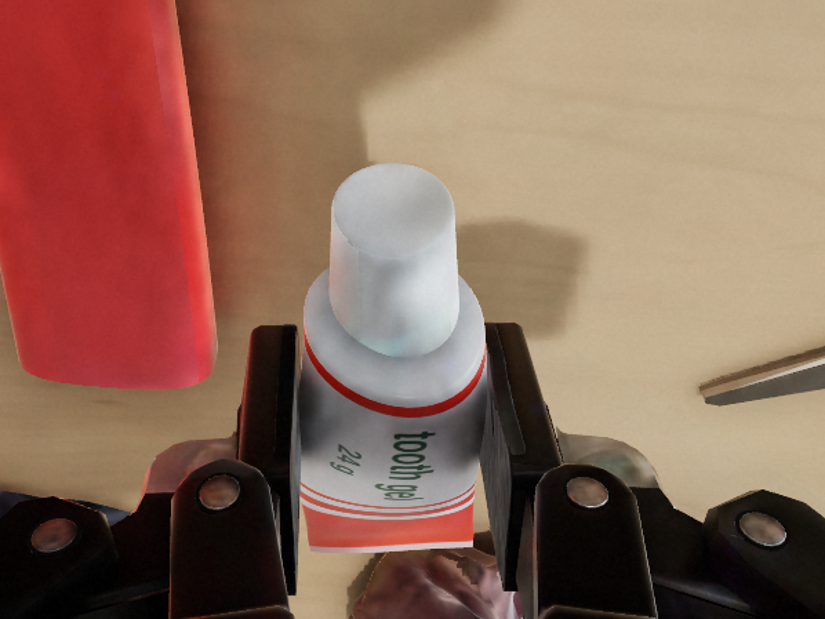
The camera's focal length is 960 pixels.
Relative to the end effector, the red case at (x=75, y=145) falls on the left.
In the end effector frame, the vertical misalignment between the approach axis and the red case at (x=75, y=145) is 3 cm up.
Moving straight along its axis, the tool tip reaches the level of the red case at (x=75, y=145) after 2 cm.
